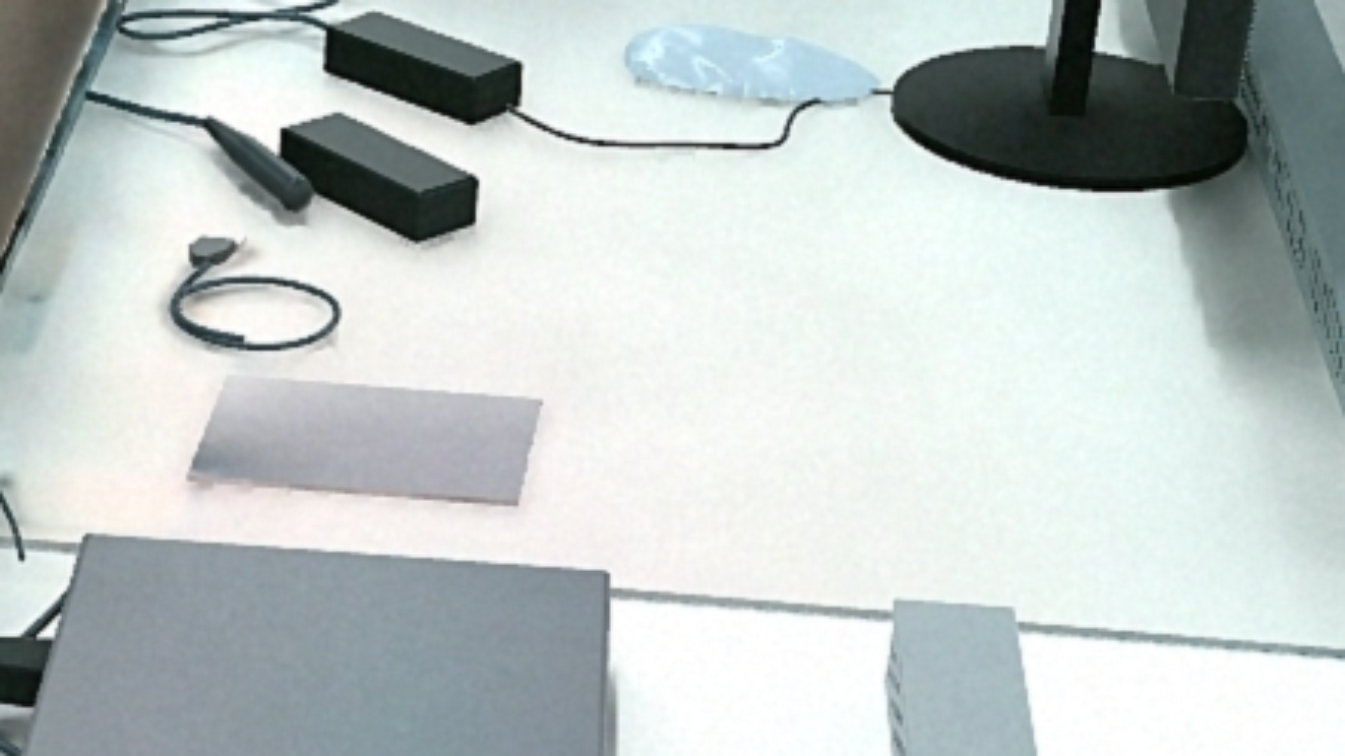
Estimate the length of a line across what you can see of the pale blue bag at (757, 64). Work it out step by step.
Actual size ≈ 14.9 cm
Endpoints: (625, 45), (881, 82)
Apparent size = √((881 − 625)² + (82 − 45)²) = 259 px
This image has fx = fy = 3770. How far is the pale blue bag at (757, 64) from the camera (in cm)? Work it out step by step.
Depth = focal length × actual size ÷ apparent size = 3770 × 14.9 ÷ 259 = 216.9 cm
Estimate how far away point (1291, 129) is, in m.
2.029
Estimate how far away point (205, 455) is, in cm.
171.5
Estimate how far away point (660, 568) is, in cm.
165.1
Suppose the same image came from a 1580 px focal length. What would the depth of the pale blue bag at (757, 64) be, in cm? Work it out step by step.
Depth = focal length × actual size ÷ apparent size = 1580 × 14.9 ÷ 259 = 90.9 cm
